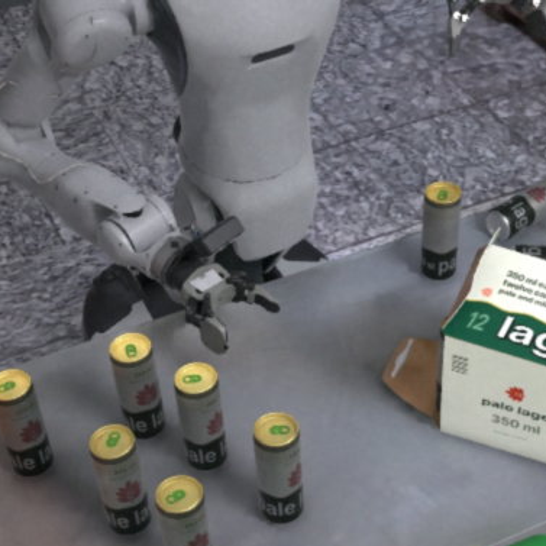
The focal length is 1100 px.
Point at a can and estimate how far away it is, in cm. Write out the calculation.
Pixel: (148, 422)
Endpoints: (117, 390), (159, 382)
Size in the image = √((159 - 117)² + (390 - 382)²) = 43 px
True size ≈ 5.6 cm
Distance = focal length · true size / size in the image = 1100 · 5.6 / 43 = 143.3 cm
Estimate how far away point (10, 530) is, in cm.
141.6
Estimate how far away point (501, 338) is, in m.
1.38
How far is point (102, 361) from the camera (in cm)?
163.8
